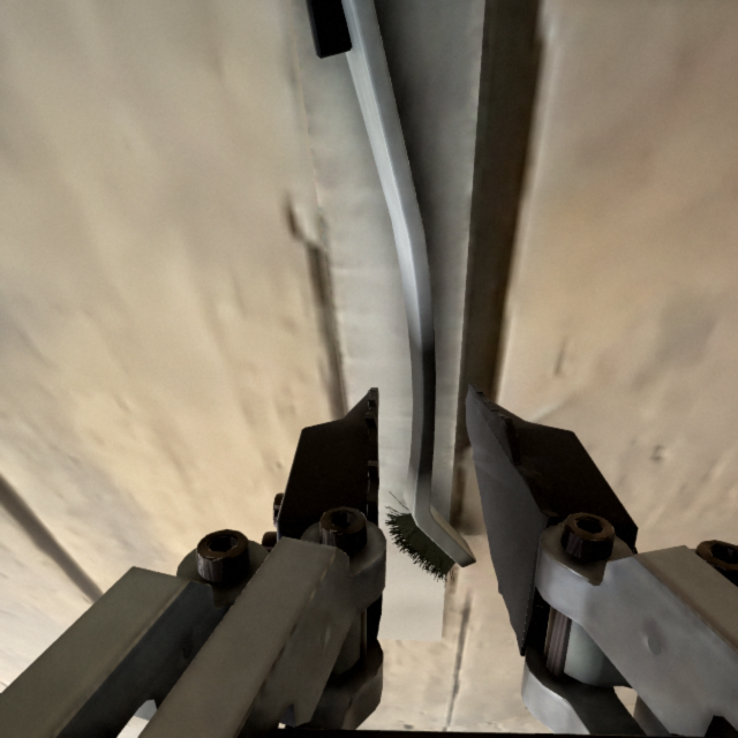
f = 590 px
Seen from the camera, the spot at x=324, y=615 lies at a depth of 0.05 metres.
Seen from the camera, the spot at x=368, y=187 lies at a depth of 0.13 metres.
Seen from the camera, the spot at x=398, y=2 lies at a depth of 0.11 metres.
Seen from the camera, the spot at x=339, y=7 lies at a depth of 0.10 metres.
